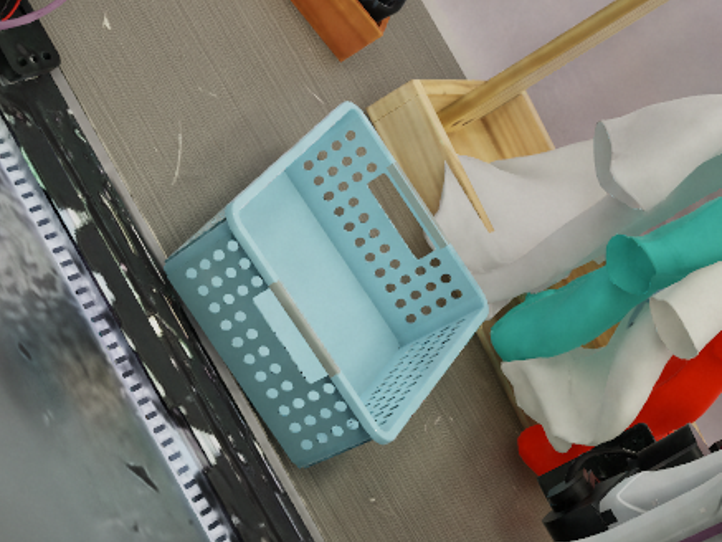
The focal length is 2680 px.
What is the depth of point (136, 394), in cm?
189.5
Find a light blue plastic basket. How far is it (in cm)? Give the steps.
Pixel: (293, 314)
Edge pixels: (255, 180), (412, 413)
Size in the image = √((412 − 255)² + (413 − 180)²) = 281 px
Real size ≈ 21.1 cm
Depth = focal length × real size ÷ size in the image = 2680 × 21.1 ÷ 281 = 201.2 cm
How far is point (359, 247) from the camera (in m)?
2.221
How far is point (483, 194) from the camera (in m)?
2.405
